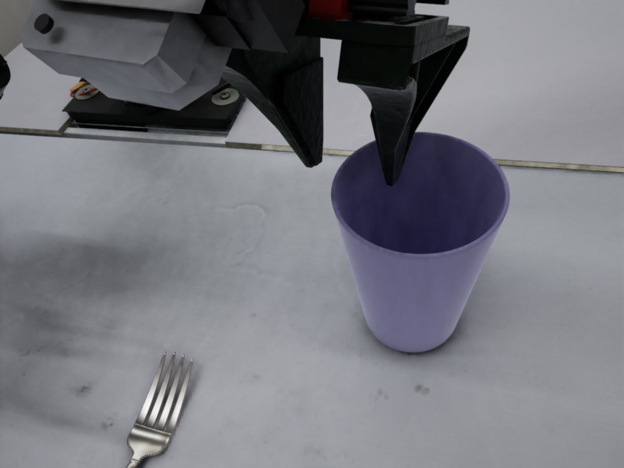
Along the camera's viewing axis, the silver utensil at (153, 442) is 11.4 in out.
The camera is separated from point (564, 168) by 15.5 in.
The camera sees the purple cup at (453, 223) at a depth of 11.3 in.
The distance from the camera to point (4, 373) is 13.3 in.
